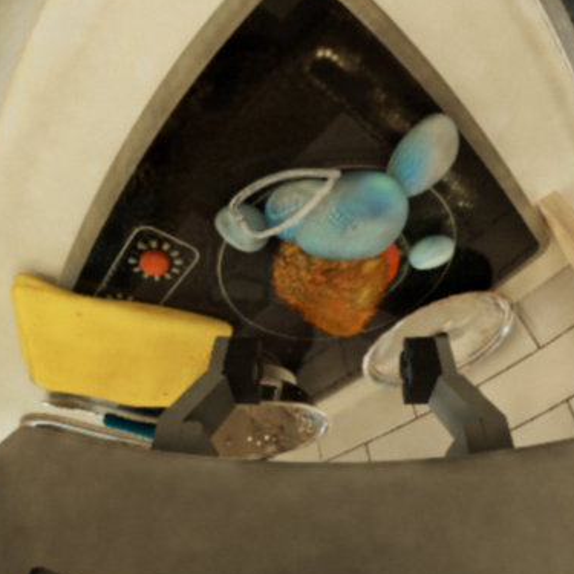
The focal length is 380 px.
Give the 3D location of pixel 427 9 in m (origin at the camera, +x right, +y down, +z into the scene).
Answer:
(0.041, -0.085, 0.090)

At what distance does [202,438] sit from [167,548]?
0.035 metres

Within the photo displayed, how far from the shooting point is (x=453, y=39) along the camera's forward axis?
97mm

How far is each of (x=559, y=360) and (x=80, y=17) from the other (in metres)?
0.272

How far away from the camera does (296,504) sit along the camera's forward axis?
2.95 inches

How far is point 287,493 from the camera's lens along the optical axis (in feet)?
0.252

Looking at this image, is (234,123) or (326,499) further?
(234,123)

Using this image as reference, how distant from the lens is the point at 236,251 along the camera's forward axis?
0.504 feet

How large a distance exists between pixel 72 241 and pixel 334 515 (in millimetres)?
139

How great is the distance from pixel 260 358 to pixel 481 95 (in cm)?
12.3

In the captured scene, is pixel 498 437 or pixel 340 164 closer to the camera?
pixel 498 437

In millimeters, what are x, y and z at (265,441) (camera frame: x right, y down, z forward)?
(-17, 110, 259)

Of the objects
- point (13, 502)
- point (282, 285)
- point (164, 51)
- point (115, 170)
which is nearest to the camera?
point (13, 502)

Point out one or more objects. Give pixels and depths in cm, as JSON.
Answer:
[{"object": "blue handled metal utensil", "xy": [121, 424], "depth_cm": 25.3}, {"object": "yellow folded cloth", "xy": [97, 358], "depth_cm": 18.9}, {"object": "light blue plush toy", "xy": [337, 216], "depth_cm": 11.4}]

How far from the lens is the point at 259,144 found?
119 mm

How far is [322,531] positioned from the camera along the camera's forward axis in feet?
0.229

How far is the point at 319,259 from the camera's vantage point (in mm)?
137

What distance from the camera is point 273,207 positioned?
0.129 metres
